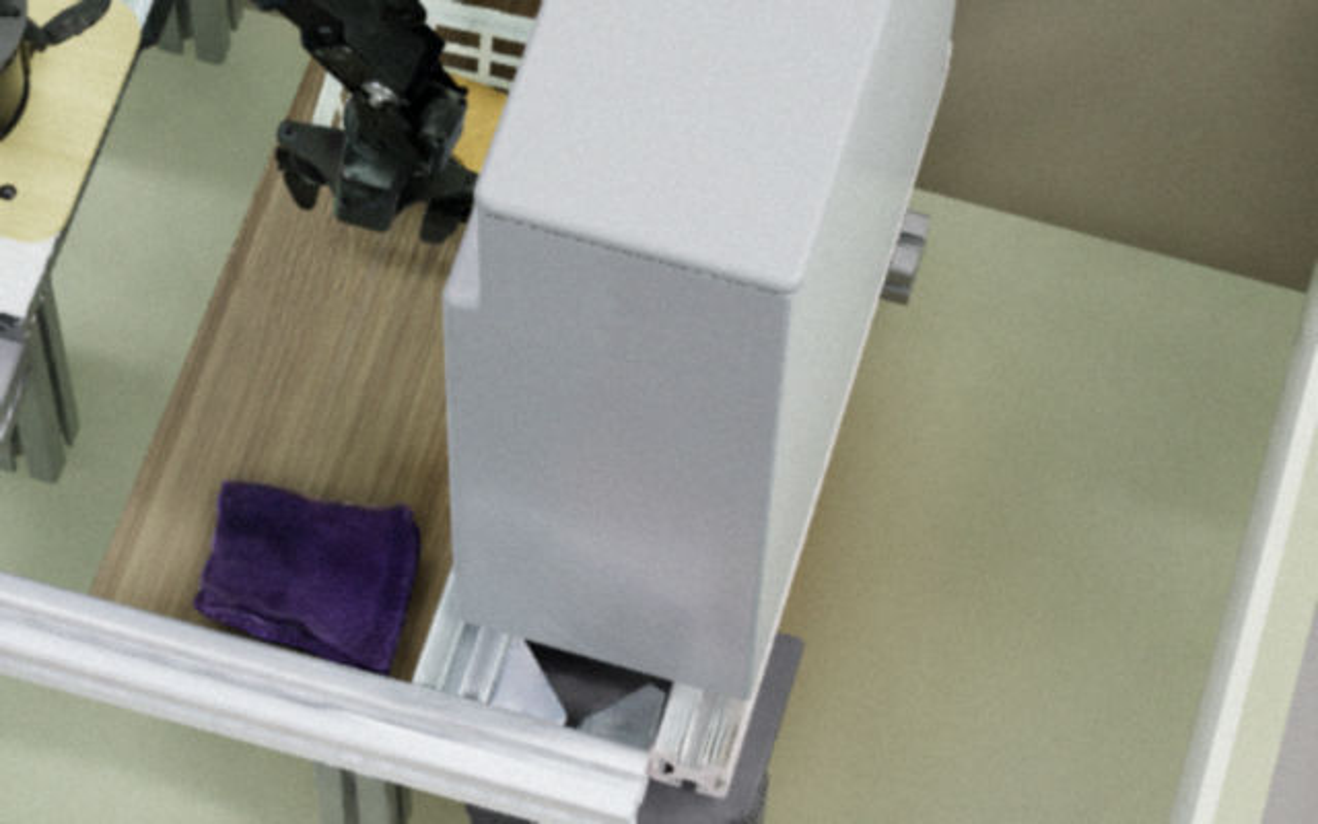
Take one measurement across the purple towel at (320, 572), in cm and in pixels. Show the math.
Physical span: about 10.2 cm
Endpoints: (212, 548), (411, 593)
Span in pixels = sqrt((411 - 212)^2 + (593 - 548)^2) = 204 px
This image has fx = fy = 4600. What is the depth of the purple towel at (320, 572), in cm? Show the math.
Depth = focal length * physical span / span in pixels = 4600 * 10.2 / 204 = 230.0 cm
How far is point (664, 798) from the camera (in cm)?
227.0
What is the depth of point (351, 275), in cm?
239.0
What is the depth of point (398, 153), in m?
2.149
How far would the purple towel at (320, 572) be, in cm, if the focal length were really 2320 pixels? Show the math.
Depth = focal length * physical span / span in pixels = 2320 * 10.2 / 204 = 116.0 cm
